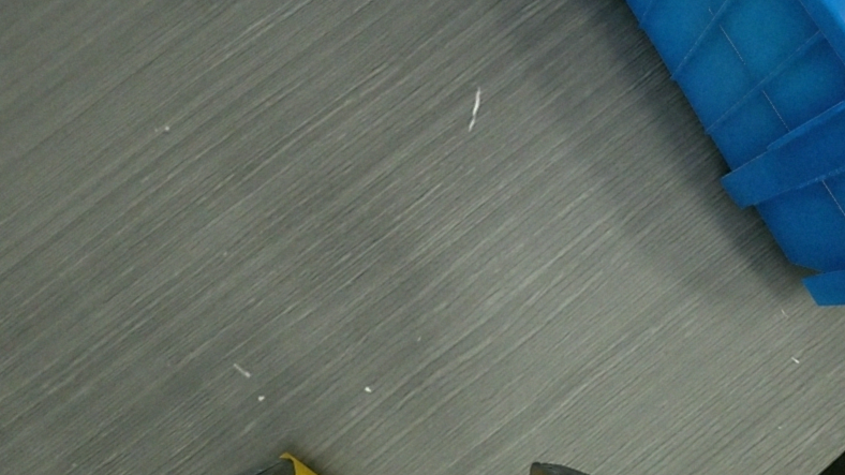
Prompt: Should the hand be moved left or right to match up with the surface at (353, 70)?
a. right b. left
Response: b

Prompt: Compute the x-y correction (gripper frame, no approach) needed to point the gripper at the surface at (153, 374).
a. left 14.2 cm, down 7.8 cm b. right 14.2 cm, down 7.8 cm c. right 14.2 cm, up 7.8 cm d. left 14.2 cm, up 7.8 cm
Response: a

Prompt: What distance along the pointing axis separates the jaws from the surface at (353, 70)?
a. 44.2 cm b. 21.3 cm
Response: b

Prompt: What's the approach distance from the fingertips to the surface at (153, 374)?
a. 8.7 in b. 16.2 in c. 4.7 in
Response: c

